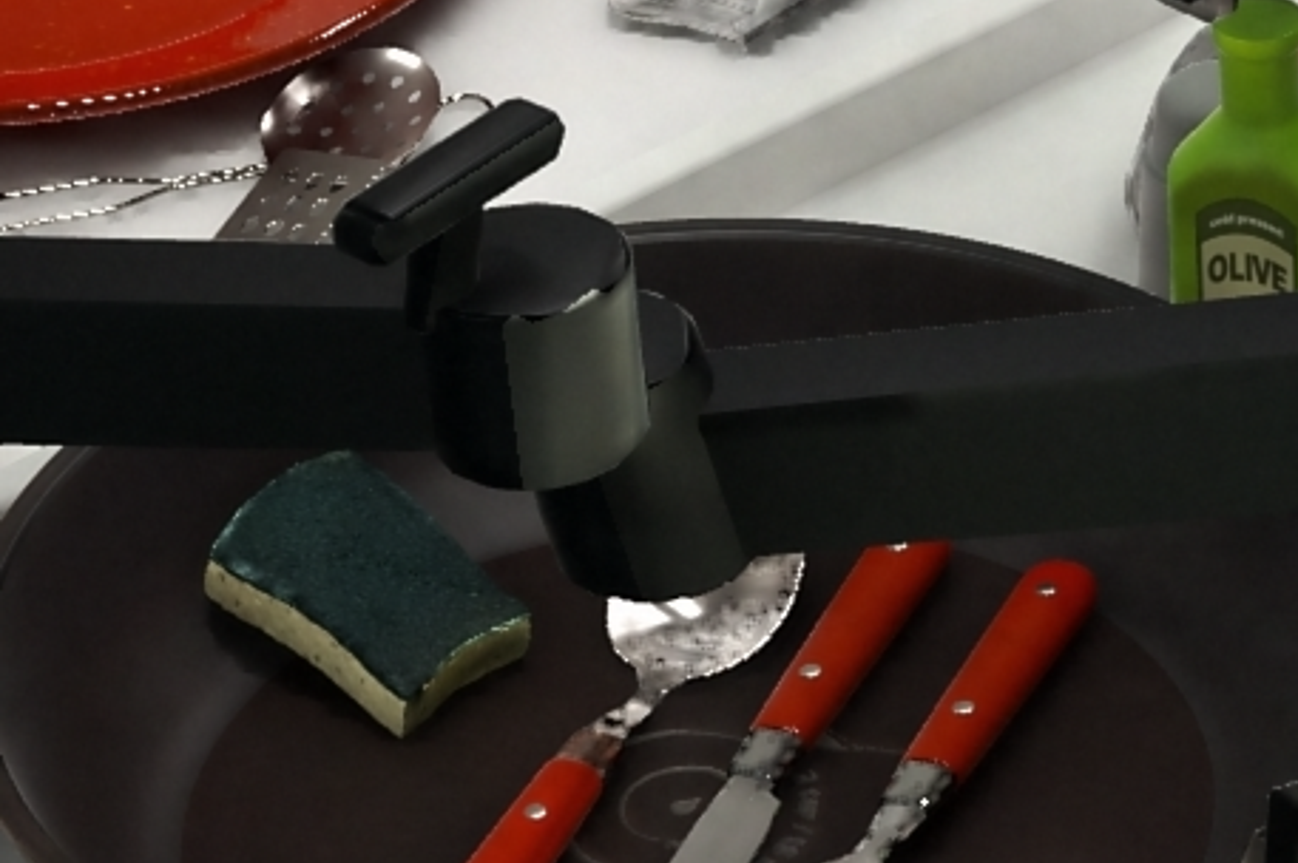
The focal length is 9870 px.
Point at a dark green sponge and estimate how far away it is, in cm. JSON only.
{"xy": [302, 572], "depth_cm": 218.1}
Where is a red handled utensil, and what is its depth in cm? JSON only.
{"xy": [663, 660], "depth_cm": 218.7}
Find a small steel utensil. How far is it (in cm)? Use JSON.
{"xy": [325, 112], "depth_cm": 240.1}
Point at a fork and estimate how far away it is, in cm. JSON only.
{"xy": [1026, 631], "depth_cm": 217.7}
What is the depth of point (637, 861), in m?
2.13
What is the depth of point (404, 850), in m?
2.13
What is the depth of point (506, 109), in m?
1.29
